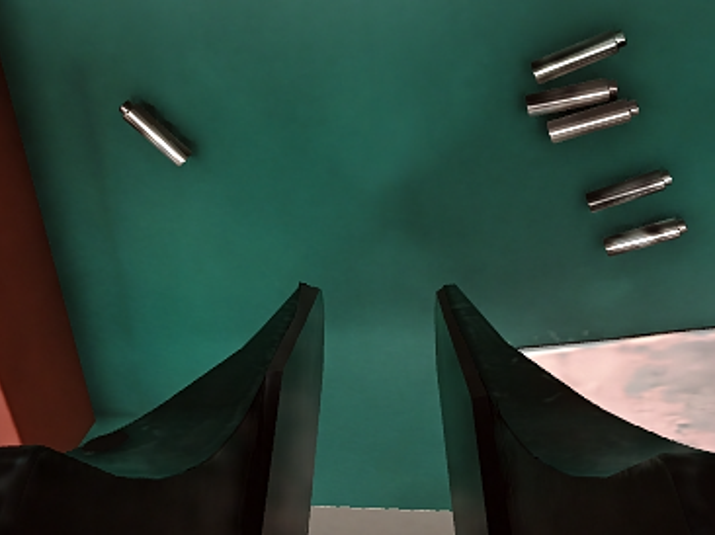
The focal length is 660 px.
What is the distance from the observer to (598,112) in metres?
0.15

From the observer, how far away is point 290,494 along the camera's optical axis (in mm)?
106

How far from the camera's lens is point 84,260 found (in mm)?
214

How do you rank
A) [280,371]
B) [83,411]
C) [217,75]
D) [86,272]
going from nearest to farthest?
[280,371], [217,75], [86,272], [83,411]

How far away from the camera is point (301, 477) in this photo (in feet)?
0.39

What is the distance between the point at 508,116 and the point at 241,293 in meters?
0.10

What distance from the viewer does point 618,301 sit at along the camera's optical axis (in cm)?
19.3

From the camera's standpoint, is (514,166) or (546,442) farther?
(514,166)

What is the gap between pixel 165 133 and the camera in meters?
0.17

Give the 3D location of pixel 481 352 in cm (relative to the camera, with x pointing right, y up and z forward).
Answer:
(2.0, -1.3, 10.3)

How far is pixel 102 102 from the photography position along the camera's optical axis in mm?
177

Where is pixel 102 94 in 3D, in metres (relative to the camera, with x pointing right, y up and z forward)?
(-0.068, 0.046, 0.175)

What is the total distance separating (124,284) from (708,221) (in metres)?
0.18

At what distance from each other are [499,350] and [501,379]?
1.1cm

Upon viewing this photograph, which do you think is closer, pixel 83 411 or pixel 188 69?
pixel 188 69

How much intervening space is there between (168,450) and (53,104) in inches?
5.47

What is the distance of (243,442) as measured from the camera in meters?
0.08
